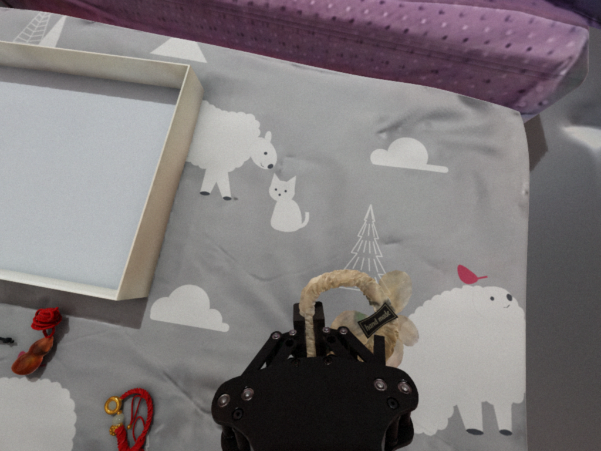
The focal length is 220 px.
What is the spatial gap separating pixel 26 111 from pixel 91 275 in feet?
0.720

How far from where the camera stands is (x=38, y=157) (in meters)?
0.247

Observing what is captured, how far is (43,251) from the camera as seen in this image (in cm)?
22.6

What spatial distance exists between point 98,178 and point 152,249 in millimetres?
109

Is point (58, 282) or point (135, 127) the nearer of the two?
point (58, 282)

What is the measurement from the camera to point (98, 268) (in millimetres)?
222

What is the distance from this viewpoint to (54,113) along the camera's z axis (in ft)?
0.849

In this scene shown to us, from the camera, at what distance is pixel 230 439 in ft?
0.329

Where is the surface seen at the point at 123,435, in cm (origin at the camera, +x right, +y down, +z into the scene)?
(-15.5, 18.3, 19.2)

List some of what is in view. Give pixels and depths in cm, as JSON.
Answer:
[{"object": "red string bracelet", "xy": [122, 441], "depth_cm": 19.0}, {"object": "orange gourd pendant", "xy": [50, 316], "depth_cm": 20.0}]

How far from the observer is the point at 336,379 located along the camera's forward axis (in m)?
0.102

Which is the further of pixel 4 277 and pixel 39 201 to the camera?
pixel 39 201

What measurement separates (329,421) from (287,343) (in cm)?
5.2

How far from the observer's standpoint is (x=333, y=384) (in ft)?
0.330

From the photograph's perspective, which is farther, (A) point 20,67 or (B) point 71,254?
(A) point 20,67

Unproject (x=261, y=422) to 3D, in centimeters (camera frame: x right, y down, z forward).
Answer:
(-1.6, 7.9, 8.8)

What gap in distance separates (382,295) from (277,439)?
9.9 cm

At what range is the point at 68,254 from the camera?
0.739 ft
